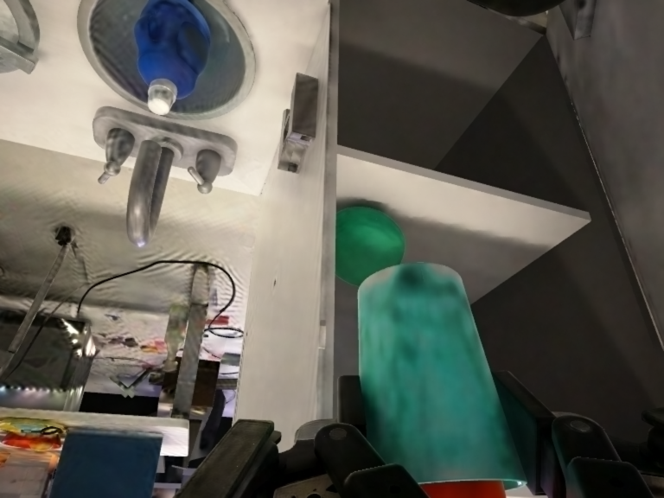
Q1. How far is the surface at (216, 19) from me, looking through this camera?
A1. 48.3 centimeters

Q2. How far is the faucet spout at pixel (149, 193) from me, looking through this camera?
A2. 41.4 centimeters

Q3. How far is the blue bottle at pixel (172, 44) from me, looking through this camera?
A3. 42.5 centimeters

